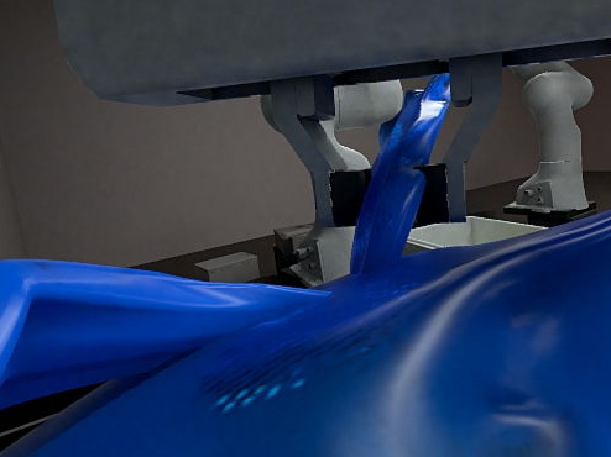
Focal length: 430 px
In this picture, how far from the camera is the spot at (574,394) (inches)? 2.9 in
What distance is there between the spot at (574,394) and the spot at (579,78) (inches)? 51.8 in
What is the depth value of the spot at (600,52) (inches)? 4.5 in
i need the depth for the spot at (513,277)
Use inches. 3.2 in
distance from camera to the spot at (440,409) (inches)? 2.4 in
Range to the spot at (152,397) (inches)? 2.6 in
depth of the spot at (579,78)
Use inches. 42.6 in
